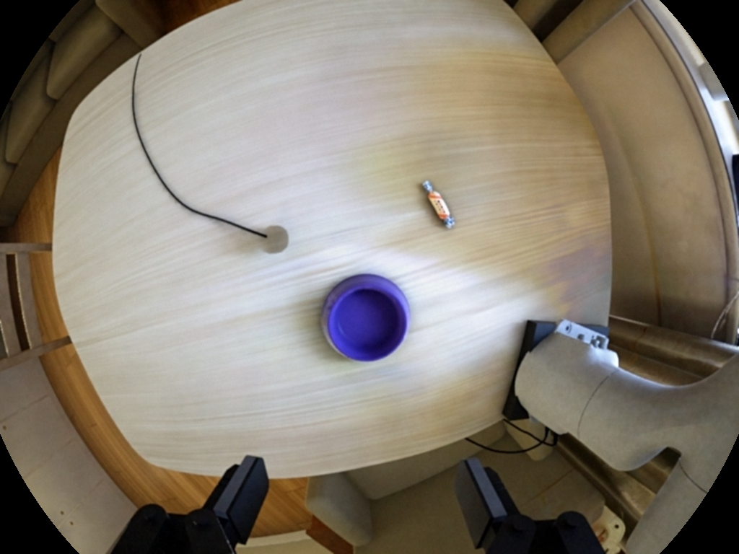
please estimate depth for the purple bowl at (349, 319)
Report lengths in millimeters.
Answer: ~366 mm
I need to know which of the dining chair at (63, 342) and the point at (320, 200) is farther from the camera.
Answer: the dining chair at (63, 342)
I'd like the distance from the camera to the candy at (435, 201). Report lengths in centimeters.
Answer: ~34.9 cm
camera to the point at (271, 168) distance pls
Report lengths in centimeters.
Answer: ~34.5 cm
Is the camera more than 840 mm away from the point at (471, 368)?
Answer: no
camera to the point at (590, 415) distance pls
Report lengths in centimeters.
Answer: ~22.1 cm
